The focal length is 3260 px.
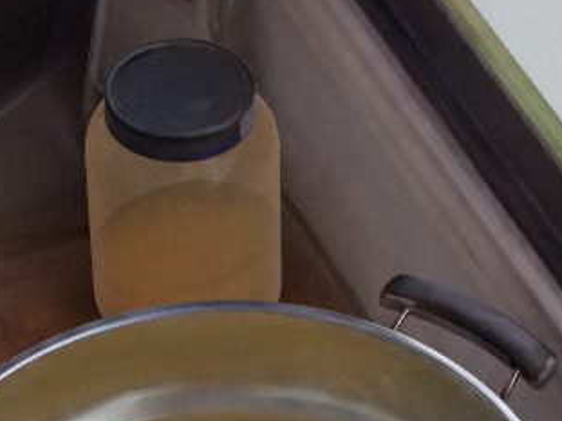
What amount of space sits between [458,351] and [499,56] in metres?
0.209

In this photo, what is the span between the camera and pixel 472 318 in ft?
5.801

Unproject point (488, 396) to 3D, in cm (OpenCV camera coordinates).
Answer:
(11.0, 9.9, 172.9)

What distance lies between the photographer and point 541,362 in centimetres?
174.4

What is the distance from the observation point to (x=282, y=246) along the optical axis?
2138 mm

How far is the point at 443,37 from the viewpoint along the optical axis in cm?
187.3

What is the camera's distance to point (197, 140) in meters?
1.952

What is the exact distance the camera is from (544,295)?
70.65 inches

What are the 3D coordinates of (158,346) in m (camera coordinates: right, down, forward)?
(-0.068, 0.075, 1.791)

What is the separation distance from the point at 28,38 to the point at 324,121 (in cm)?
27.6

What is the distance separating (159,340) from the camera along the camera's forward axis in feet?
5.867

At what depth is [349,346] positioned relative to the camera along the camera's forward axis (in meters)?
1.779

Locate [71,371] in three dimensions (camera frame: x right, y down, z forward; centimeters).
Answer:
(-11.4, 8.8, 177.7)

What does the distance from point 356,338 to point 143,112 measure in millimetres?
263

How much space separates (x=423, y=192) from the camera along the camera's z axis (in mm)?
1919
